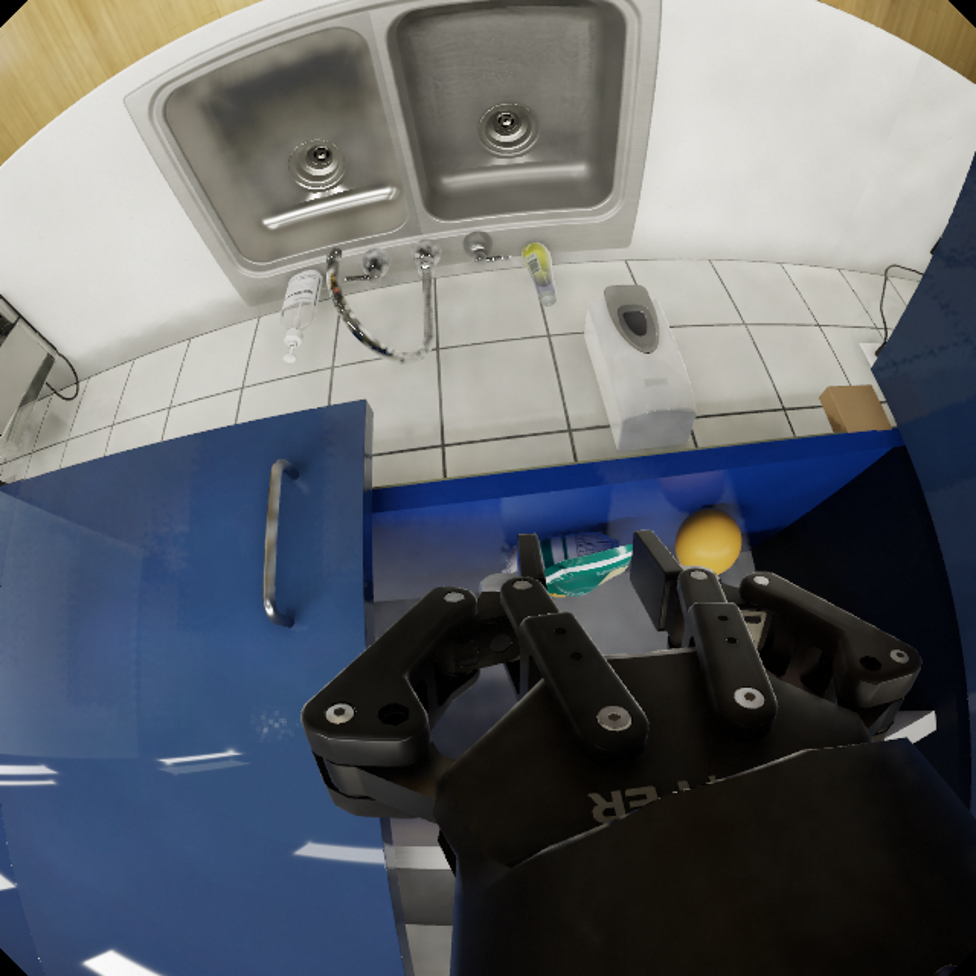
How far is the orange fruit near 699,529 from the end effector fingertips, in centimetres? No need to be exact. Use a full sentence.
The gap between the jaw tips and the orange fruit near 699,529 is about 23 cm.
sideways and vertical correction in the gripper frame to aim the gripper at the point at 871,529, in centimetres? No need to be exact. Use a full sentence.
To line the gripper up with the point at 871,529 in its own frame, it should move 33 cm right and 6 cm down.
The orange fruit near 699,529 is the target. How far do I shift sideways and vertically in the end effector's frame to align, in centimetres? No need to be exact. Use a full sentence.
The alignment correction needed for the orange fruit near 699,529 in the gripper's own frame is 14 cm right and 6 cm down.
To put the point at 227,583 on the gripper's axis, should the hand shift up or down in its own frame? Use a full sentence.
In the gripper frame, the vertical direction toward the point at 227,583 is down.
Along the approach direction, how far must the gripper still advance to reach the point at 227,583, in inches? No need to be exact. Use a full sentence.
Projected onto the approach axis, the distance from the fingertips to the point at 227,583 comes to 3 in.
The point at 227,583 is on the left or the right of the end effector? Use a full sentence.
Measured against the claw, the point at 227,583 lies left.
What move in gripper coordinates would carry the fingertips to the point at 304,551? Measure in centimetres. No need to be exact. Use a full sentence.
In the end effector's own frame, reaching the point at 304,551 takes a move of 16 cm left, 5 cm down and 10 cm forward.
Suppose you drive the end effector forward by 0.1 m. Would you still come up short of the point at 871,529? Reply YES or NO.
YES
